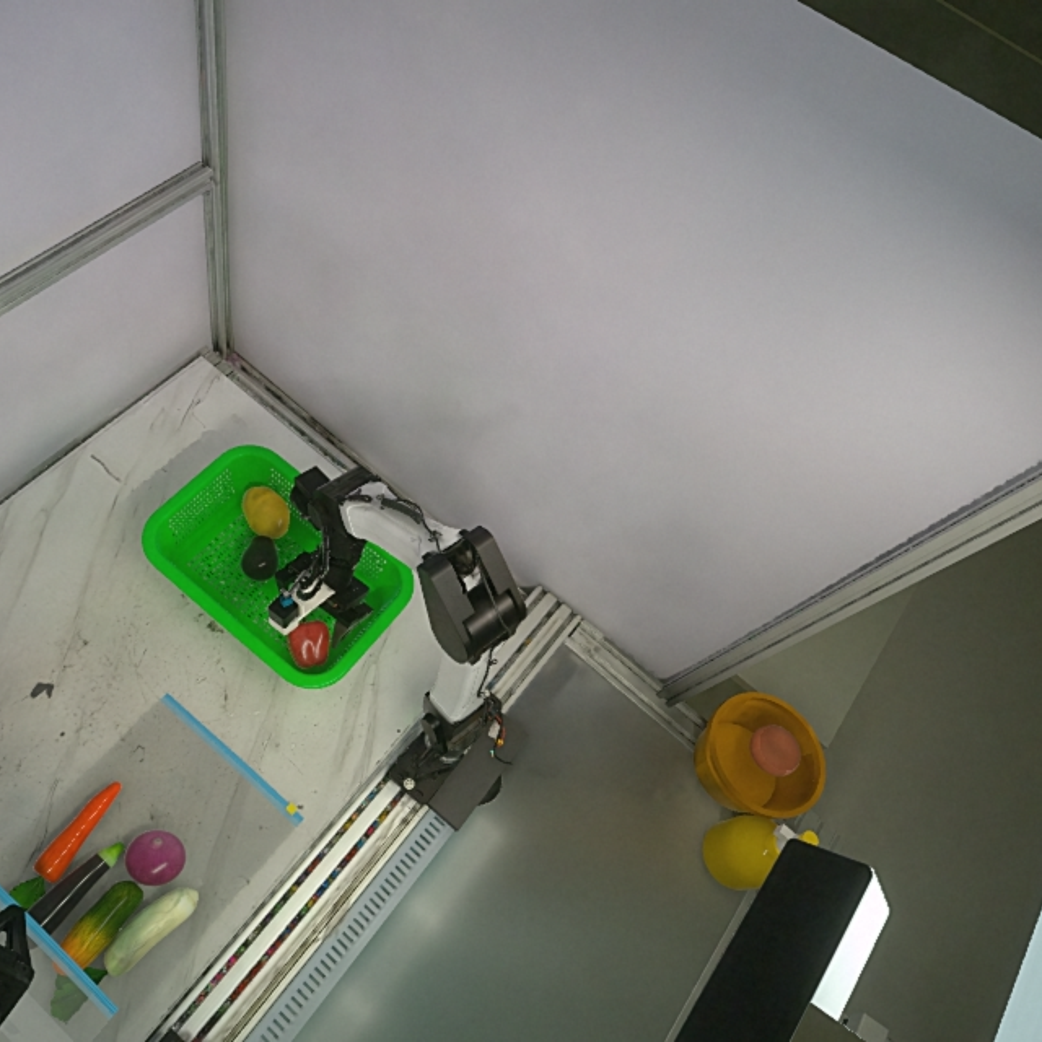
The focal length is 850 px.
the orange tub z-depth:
123.1 cm.
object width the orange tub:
19.0 cm.
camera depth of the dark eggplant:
105.8 cm.
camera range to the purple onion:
108.4 cm.
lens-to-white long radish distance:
104.6 cm.
